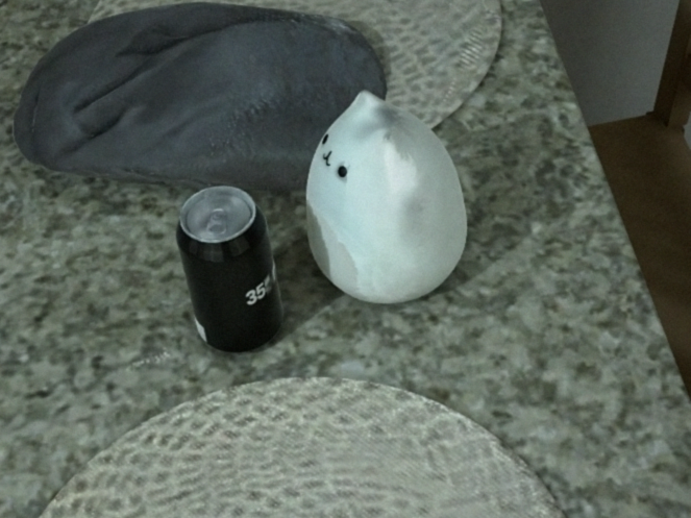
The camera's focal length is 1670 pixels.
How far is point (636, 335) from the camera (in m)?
1.216
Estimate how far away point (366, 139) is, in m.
1.185
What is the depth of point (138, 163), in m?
1.326
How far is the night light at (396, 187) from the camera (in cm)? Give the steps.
Real span: about 14.0 cm
Edges: (342, 290), (428, 127)
Span in pixels = sqrt((428 - 342)^2 + (290 - 127)^2) = 184 px
Depth = focal length * real span / span in pixels = 1670 * 14.0 / 184 = 127.1 cm
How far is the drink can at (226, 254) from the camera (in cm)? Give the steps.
Real span: about 12.7 cm
Edges: (210, 187), (250, 350)
Span in pixels = sqrt((250 - 210)^2 + (350 - 187)^2) = 168 px
Depth = focal length * real span / span in pixels = 1670 * 12.7 / 168 = 126.2 cm
